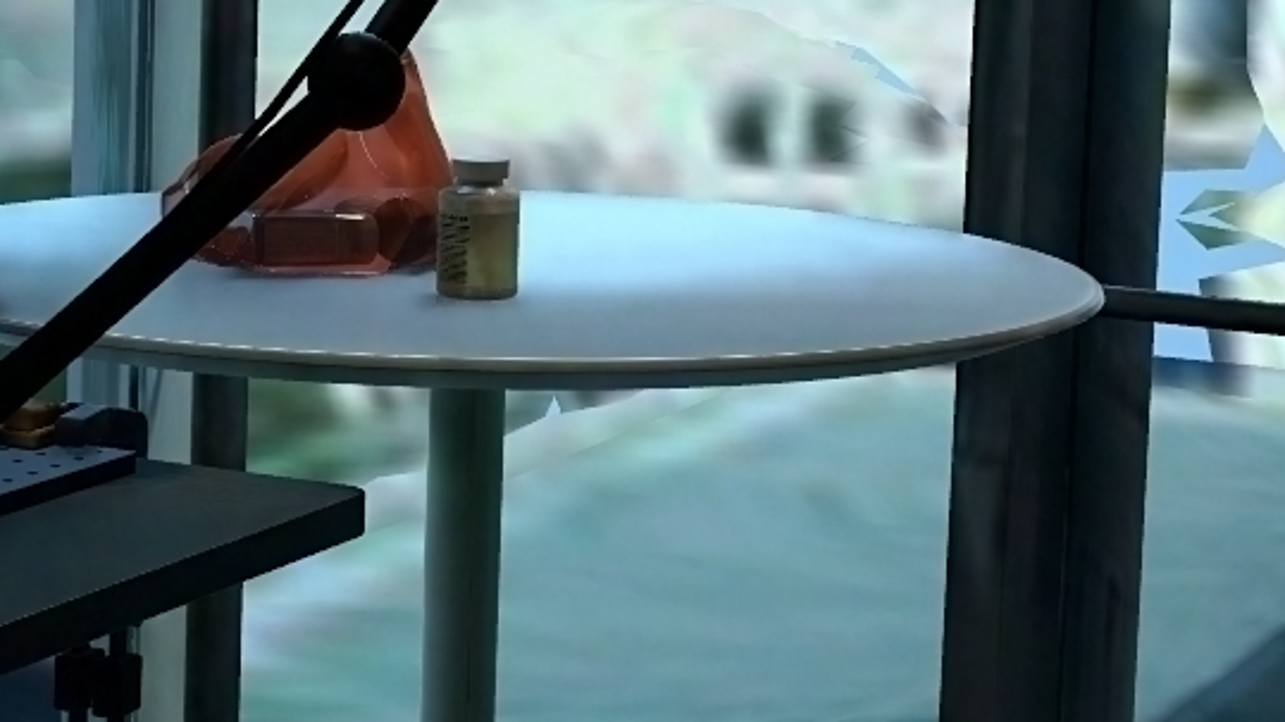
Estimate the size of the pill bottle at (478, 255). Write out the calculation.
True size ≈ 8.0 cm
Endpoints: (478, 181), (478, 300)
Size in pixels = 300 - 181 = 119 px
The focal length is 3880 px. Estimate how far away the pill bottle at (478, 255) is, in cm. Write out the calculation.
Distance from the camera = focal length * true size / size in pixels = 3880 * 8.0 / 119 = 260.8 cm
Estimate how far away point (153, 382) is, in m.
4.232
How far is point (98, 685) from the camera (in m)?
2.354
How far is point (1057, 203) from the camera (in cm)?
379.9
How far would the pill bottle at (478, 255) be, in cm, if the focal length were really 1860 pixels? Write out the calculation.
Distance from the camera = focal length * true size / size in pixels = 1860 * 8.0 / 119 = 125.0 cm
